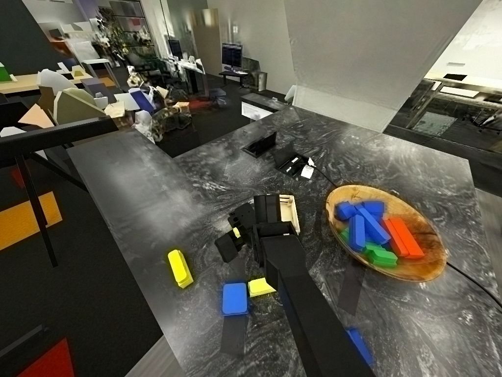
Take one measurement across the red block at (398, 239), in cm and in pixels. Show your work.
Actual span ≈ 7.4 cm
Edge pixels: (390, 245), (410, 233)
Span in pixels = √((410 - 390)² + (245 - 233)²) = 23 px
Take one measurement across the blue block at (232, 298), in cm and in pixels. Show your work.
Actual span ≈ 6.0 cm
Edge pixels: (223, 299), (246, 298)
Span in pixels = √((246 - 223)² + (299 - 298)²) = 23 px
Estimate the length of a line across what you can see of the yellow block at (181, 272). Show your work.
Actual span ≈ 10.8 cm
Edge pixels: (173, 250), (186, 286)
Span in pixels = √((186 - 173)² + (286 - 250)²) = 38 px
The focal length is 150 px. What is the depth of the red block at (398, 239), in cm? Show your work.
Depth = focal length × actual span / span in pixels = 150 × 7.4 / 23 = 48.3 cm
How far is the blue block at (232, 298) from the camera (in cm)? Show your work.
Depth = focal length × actual span / span in pixels = 150 × 6.0 / 23 = 39.1 cm
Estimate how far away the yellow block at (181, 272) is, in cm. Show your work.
Depth = focal length × actual span / span in pixels = 150 × 10.8 / 38 = 42.6 cm
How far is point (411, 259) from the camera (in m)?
0.478
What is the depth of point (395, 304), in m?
0.426
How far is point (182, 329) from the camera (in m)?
0.374
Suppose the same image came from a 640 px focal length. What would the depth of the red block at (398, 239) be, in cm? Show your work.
Depth = focal length × actual span / span in pixels = 640 × 7.4 / 23 = 205.9 cm
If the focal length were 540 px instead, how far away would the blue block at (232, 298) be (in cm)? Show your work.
Depth = focal length × actual span / span in pixels = 540 × 6.0 / 23 = 140.9 cm
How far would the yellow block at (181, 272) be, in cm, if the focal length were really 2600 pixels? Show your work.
Depth = focal length × actual span / span in pixels = 2600 × 10.8 / 38 = 738.9 cm
